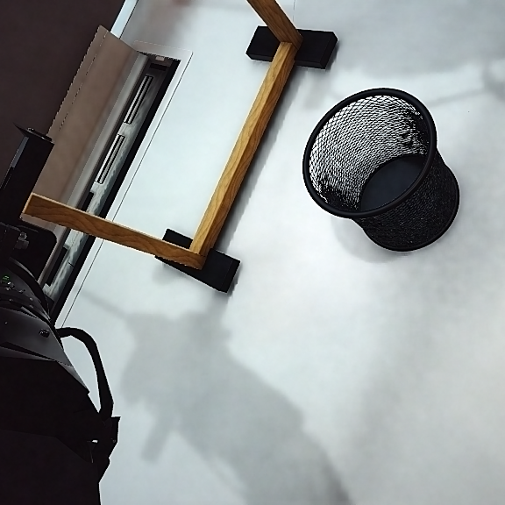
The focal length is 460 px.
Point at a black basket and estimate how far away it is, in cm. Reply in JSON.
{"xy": [383, 208], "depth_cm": 28.3}
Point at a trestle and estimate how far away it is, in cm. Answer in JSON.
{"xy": [284, 50], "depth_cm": 45.7}
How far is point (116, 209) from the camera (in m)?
0.55
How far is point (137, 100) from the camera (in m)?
0.77
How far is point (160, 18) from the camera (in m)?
0.61
